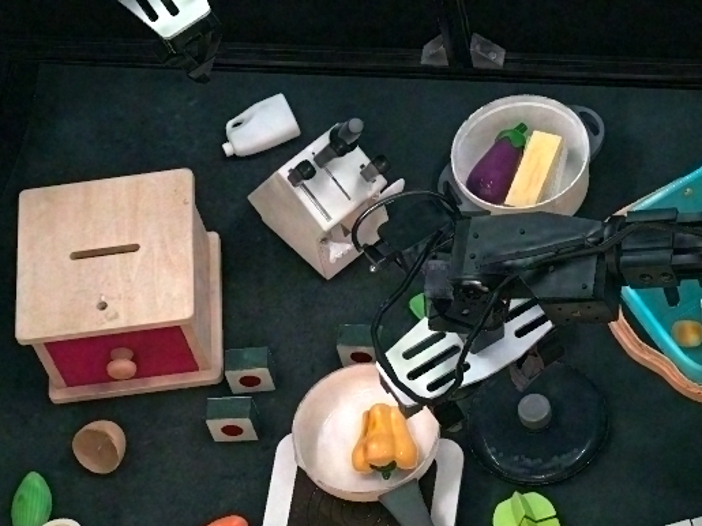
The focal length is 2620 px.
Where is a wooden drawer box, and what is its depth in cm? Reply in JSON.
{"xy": [119, 271], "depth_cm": 214.7}
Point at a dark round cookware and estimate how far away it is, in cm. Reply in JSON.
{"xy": [539, 446], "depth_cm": 209.9}
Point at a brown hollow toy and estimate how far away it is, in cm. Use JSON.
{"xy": [102, 453], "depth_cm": 218.5}
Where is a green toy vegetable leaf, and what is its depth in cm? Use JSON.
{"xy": [32, 503], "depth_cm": 216.0}
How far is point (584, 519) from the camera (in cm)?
207.3
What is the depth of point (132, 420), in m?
2.198
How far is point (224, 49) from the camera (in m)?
2.368
